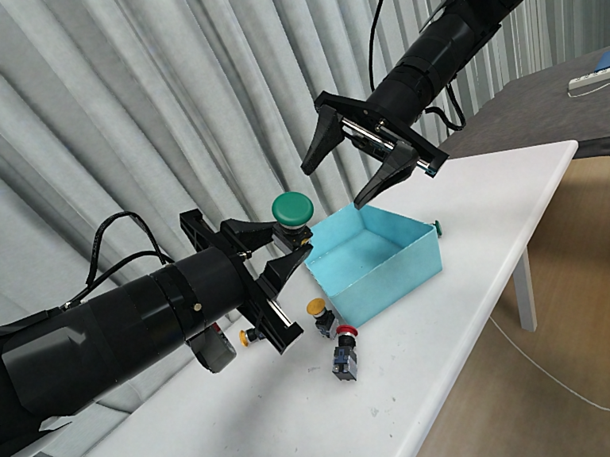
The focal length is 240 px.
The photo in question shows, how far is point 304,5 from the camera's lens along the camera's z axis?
657 millimetres

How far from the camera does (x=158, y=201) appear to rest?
0.48m

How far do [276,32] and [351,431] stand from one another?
83.2 cm

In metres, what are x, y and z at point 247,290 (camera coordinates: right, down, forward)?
(-0.046, 0.050, 0.191)

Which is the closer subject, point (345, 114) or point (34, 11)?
point (345, 114)

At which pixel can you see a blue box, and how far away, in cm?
(398, 249), 57.6 cm

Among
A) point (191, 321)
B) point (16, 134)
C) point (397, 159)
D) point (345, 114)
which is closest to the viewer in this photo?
point (191, 321)

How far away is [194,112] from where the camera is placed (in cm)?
56.2

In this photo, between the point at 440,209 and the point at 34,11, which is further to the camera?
the point at 440,209

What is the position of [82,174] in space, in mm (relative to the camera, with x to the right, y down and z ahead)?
(-396, -97, 419)

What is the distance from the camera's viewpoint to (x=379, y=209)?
591 mm

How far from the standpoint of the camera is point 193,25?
48.0 centimetres

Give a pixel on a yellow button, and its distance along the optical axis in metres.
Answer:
(324, 323), 0.437 metres

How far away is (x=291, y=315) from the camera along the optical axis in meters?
0.56

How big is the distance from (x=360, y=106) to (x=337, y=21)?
2.309 ft

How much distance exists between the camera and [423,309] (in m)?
0.41

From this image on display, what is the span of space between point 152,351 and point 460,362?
1.232ft

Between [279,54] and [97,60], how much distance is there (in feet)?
1.28

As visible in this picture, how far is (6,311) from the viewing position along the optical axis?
1.372 ft

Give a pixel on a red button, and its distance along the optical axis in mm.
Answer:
[342,352], 371 mm
